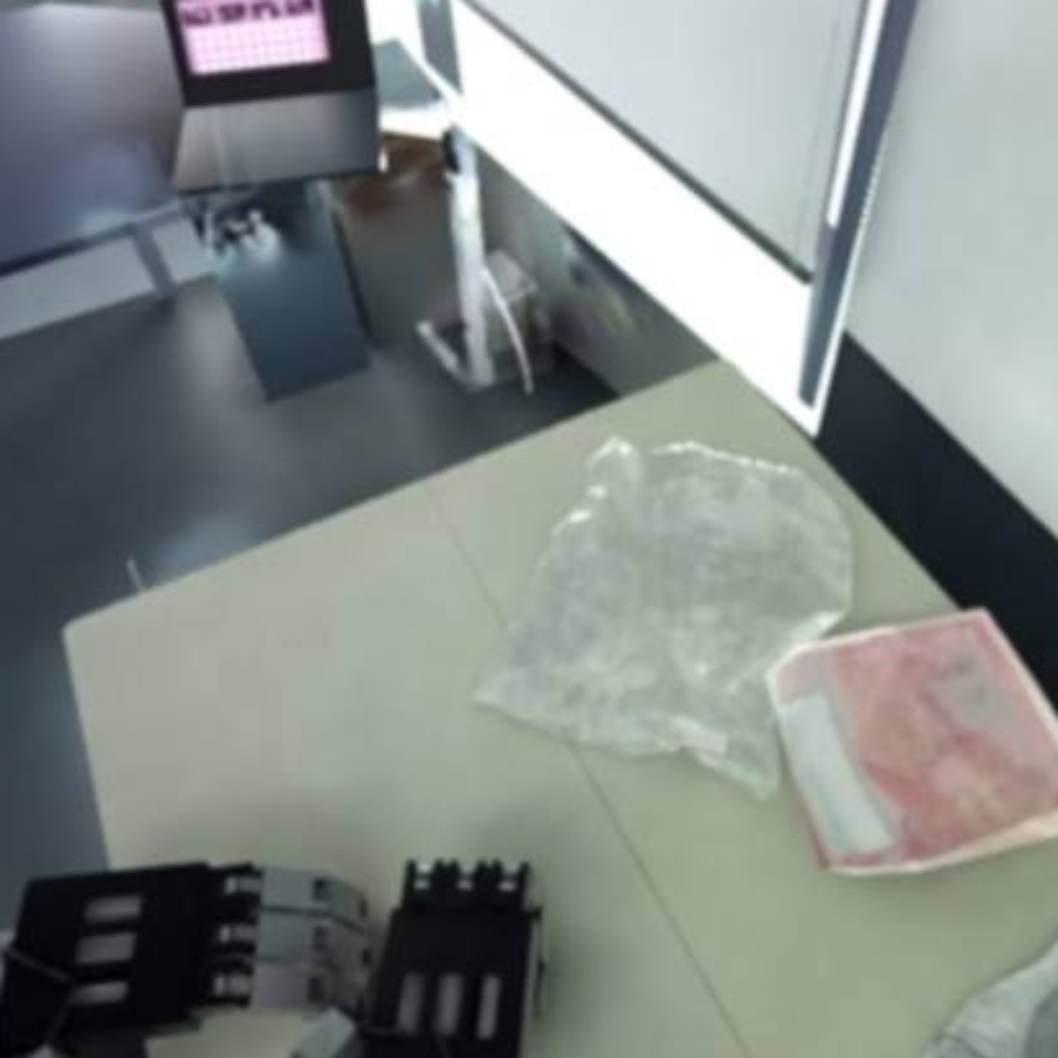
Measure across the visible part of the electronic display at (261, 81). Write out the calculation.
Physical size ≈ 33.8 cm
Edges: (181, 90), (376, 70)
Apparent size = √((376 - 181)² + (90 - 70)²) = 196 px
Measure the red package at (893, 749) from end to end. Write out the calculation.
Physical size ≈ 23.0 cm
Edges: (792, 775), (1052, 710)
Apparent size = √((1052 - 792)² + (775 - 710)²) = 268 px
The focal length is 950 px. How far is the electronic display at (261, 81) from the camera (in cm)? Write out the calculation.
Depth = focal length × physical size / apparent size = 950 × 33.8 / 196 = 163.8 cm
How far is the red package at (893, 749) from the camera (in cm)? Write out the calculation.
Depth = focal length × physical size / apparent size = 950 × 23.0 / 268 = 81.5 cm
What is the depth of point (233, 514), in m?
2.009
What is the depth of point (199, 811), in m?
0.839
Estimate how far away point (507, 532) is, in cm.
102.2
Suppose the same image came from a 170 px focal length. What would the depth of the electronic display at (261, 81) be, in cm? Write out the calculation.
Depth = focal length × physical size / apparent size = 170 × 33.8 / 196 = 29.3 cm
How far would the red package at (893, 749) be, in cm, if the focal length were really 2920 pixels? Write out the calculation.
Depth = focal length × physical size / apparent size = 2920 × 23.0 / 268 = 250.6 cm
